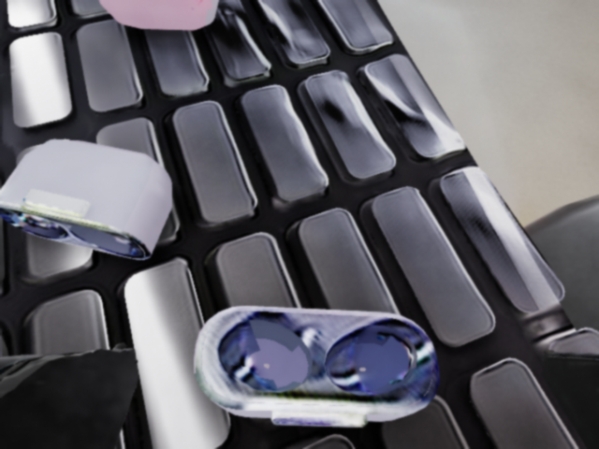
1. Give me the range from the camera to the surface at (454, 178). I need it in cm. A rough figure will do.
Around 17 cm.
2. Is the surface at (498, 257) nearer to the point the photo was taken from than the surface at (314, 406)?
Nope.
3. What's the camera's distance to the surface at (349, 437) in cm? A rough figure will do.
Around 13 cm.
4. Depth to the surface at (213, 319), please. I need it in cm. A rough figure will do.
Around 10 cm.
